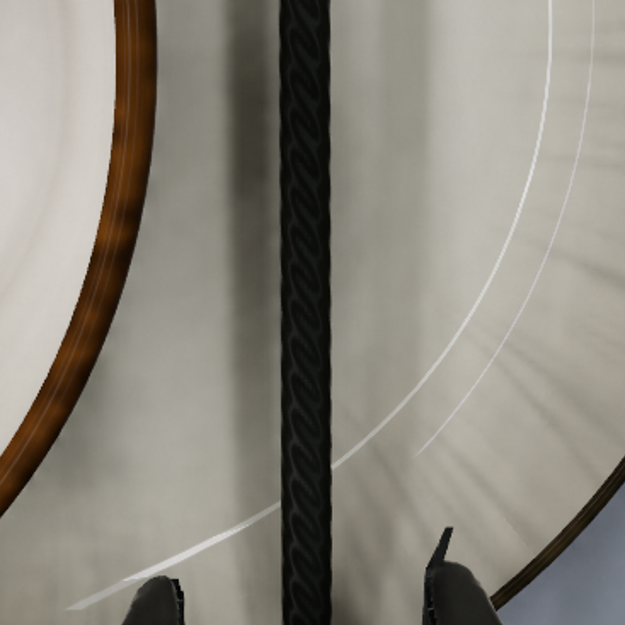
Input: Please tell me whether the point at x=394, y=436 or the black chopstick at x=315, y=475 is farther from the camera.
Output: the point at x=394, y=436
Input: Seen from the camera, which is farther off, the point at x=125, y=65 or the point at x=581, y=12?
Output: the point at x=581, y=12
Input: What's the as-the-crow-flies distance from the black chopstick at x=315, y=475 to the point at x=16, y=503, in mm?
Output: 55 mm
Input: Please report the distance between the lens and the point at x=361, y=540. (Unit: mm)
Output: 142 mm
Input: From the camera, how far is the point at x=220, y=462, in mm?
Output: 149 mm
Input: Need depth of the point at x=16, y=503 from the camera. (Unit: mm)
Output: 149 mm
